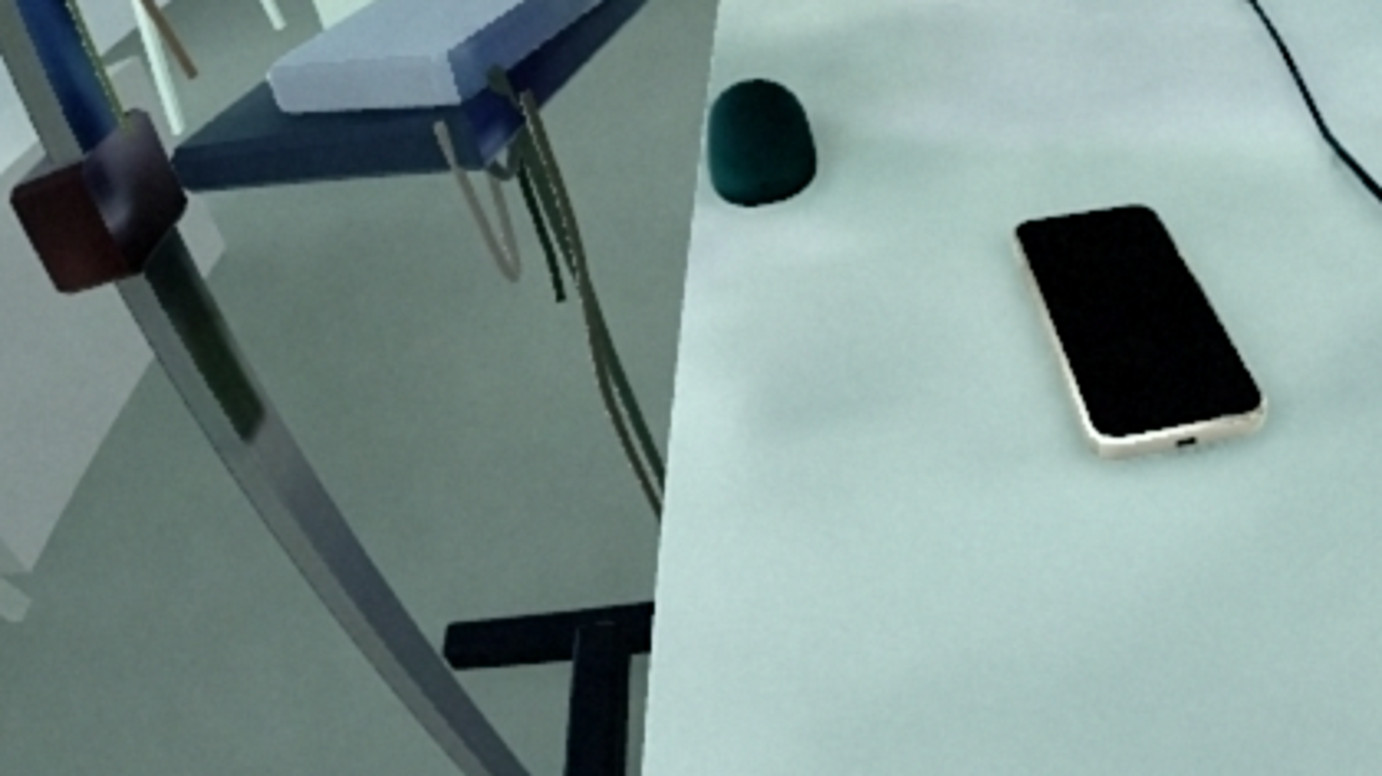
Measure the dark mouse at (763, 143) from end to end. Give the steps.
Actual size ≈ 6.3 cm
Endpoints: (704, 143), (815, 143)
Apparent size = 815 - 704 = 111 px
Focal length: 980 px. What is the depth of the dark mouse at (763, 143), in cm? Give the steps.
Depth = focal length × actual size / apparent size = 980 × 6.3 / 111 = 55.6 cm
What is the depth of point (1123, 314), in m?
0.39
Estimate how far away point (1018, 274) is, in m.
0.44
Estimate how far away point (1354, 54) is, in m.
0.57
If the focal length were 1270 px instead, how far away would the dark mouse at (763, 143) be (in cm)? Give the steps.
Depth = focal length × actual size / apparent size = 1270 × 6.3 / 111 = 72.1 cm
